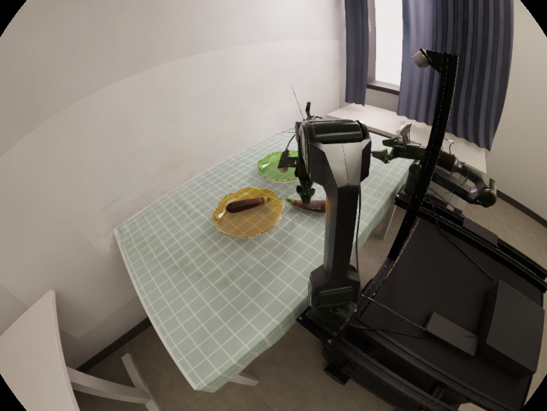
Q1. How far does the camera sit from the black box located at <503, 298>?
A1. ~352 mm.

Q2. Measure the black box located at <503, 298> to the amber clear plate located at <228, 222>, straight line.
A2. ~952 mm.

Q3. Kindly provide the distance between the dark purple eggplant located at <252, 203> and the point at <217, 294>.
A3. ~342 mm.

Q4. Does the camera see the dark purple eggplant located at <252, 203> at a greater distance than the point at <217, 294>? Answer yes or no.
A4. Yes.

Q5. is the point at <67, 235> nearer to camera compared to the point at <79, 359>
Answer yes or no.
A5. Yes.

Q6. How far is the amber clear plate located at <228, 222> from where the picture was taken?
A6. ~760 mm.

